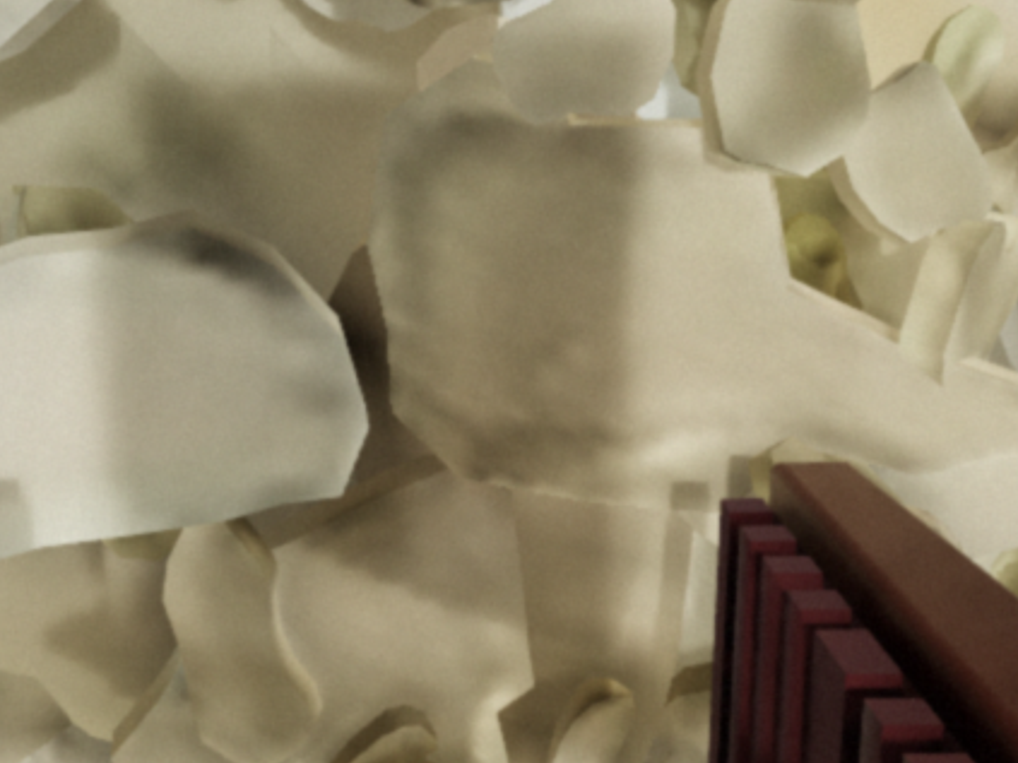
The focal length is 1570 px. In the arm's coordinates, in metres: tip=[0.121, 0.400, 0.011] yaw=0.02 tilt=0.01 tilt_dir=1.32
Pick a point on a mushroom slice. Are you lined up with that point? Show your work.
Mushroom slice: at (311, 607)
Where the gripper would land: (360, 564)
Offset right in the image ≈ -0.003 m
Offset up in the image ≈ -0.003 m
Image right, in the arm's axes = (cos(yaw), sin(yaw)) = (cos(0.02), sin(0.02)) = (1.000, 0.020)
Image up, in the arm's axes = (-sin(yaw), cos(yaw)) = (-0.020, 1.000)
Move = offset right * image right + offset up * image up = -0.003 * (1.000, 0.020) + (-0.003) * (-0.020, 1.000) = (-0.003, -0.003) m
Goal = tip + move = (0.121, 0.400) + (-0.003, -0.003) = (0.118, 0.397) m
Length of the move = sqrt((-0.003)^2 + (-0.003)^2) = 0.004 m
Lined up (within 0.02 m)? 0.004 < 0.02, so yes
